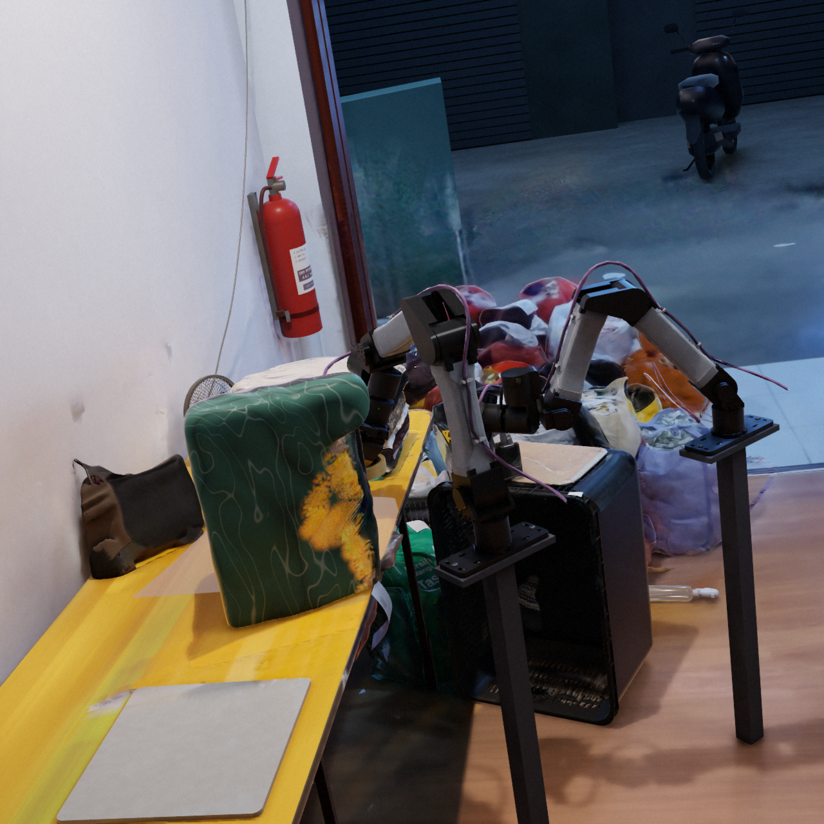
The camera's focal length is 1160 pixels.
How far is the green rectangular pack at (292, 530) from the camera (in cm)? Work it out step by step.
Actual size ≈ 38.3 cm
Edge pixels: (271, 383), (305, 611)
Apparent size = √((305 - 271)² + (611 - 383)²) = 231 px
Depth = focal length × actual size / apparent size = 1160 × 38.3 / 231 = 192.3 cm
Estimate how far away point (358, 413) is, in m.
1.833
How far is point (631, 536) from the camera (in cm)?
272.4
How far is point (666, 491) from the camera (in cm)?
333.1
